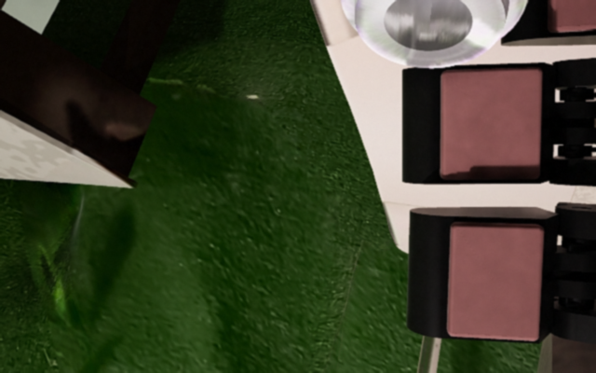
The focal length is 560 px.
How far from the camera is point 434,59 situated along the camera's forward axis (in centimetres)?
11.2

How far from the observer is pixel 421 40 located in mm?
111

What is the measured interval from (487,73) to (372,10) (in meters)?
0.03

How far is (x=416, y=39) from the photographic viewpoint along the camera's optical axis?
112mm

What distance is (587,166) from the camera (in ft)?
0.41

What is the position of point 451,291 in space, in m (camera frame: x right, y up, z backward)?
(0.031, -0.021, -0.113)

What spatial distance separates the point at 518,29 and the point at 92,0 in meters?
0.90

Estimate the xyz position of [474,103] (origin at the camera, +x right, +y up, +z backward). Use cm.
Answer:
(3.7, 1.7, -11.8)

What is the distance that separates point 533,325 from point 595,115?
0.05 m

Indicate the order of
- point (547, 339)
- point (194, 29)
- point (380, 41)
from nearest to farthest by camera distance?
1. point (380, 41)
2. point (547, 339)
3. point (194, 29)

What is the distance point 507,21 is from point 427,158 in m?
0.03

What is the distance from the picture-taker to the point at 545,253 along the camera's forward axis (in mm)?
113

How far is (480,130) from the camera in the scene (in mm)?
119

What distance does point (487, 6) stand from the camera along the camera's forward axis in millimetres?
96

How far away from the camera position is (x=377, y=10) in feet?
0.34

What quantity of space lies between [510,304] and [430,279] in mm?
16

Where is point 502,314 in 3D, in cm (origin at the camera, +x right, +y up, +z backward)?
(4.1, -2.6, -11.2)

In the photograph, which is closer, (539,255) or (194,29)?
(539,255)

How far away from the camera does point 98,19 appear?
0.88 metres

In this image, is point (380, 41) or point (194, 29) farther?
point (194, 29)

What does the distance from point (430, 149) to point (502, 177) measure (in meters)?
0.02

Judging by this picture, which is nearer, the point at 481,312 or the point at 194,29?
the point at 481,312

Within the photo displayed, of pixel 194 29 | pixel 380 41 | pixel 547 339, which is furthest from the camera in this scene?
pixel 194 29
